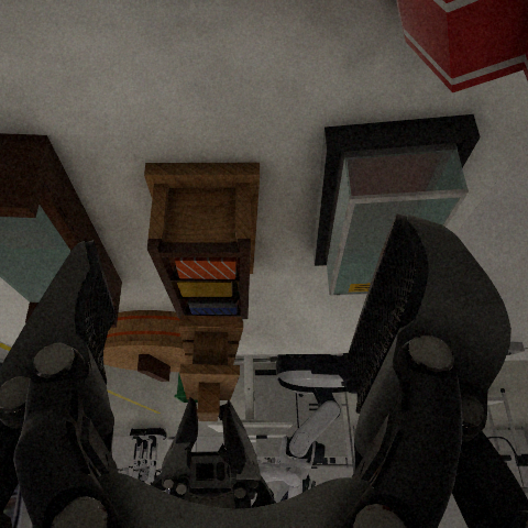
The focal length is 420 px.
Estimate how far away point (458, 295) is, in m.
0.082
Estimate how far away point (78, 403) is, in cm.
8.0
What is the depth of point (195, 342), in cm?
26.9
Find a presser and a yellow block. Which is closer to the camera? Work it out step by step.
Presser: at (207, 344), depth ≈ 26.9 cm
Yellow block: at (204, 289), depth ≈ 31.2 cm
Comparison: 26.9 < 31.2
Closer: presser
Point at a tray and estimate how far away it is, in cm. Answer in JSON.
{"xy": [468, 138], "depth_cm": 21.9}
